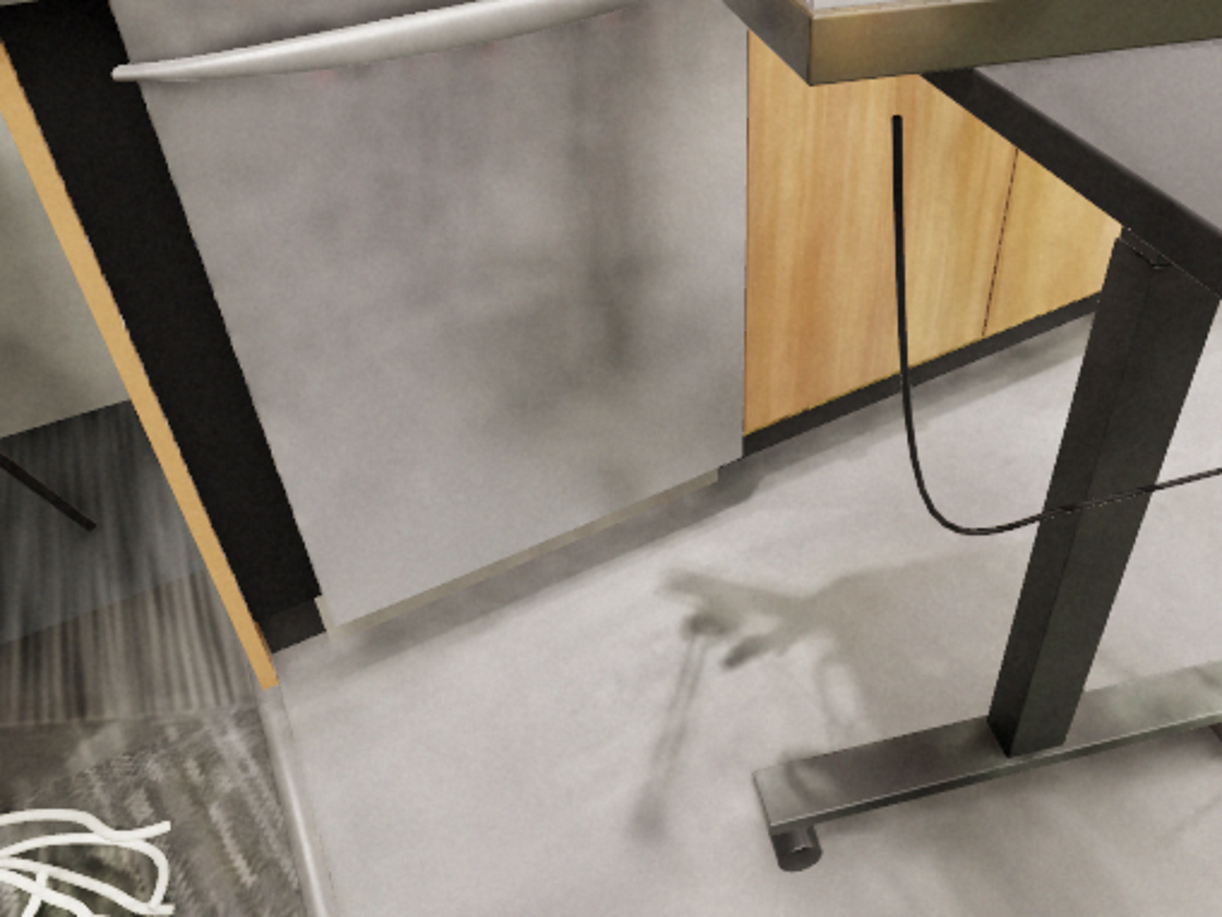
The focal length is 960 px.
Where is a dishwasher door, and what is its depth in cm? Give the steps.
Location: (565, 241)
Endpoints: (221, 309), (746, 97)
Apparent size = √((746 − 221)² + (309 − 97)²) = 566 px
Physical size ≈ 56.9 cm
Depth = focal length × physical size / apparent size = 960 × 56.9 / 566 = 96.5 cm
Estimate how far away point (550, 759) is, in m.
1.087
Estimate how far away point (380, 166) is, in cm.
87.3
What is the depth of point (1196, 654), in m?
1.175
